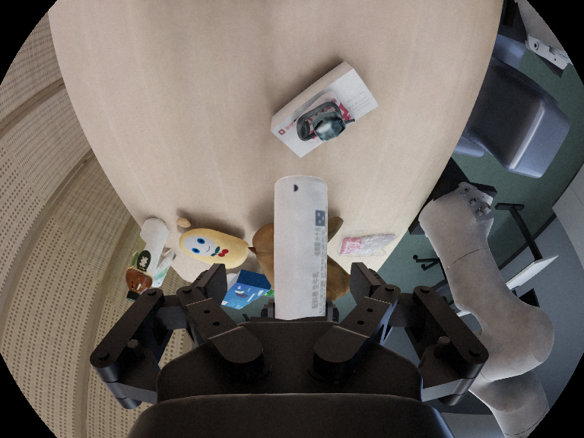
Depth to the clear plastic bag at pixel column 357, row 238, please. Measure in m. Round it. Digits only.
0.51
Would the white bottle at pixel column 299, row 258 be farther from the viewpoint than the tea bottle at pixel column 141, row 260? Return a boolean.
false
depth from camera for the yellow plush toy at pixel column 220, row 250
Measure in m. Round it. Digits only.
0.45
Tell me how far into the scene the white box at pixel column 342, row 78 sits, measured from the camera. Measure in m. Round it. Digits only.
0.21
Give me the range from the camera to the dark gadget at pixel column 331, row 123. Measure in m. Round it. Digits only.
0.22
